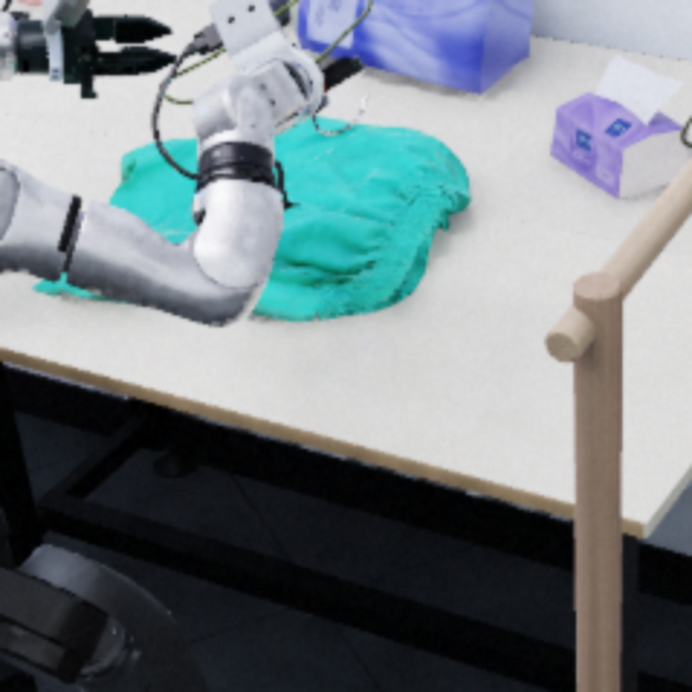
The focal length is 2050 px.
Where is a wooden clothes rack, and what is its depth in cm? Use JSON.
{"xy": [597, 427], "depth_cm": 130.4}
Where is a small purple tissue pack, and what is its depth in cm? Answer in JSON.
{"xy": [615, 117], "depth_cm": 204.2}
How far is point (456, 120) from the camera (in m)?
2.210
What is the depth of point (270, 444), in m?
2.985
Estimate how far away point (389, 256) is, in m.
1.936
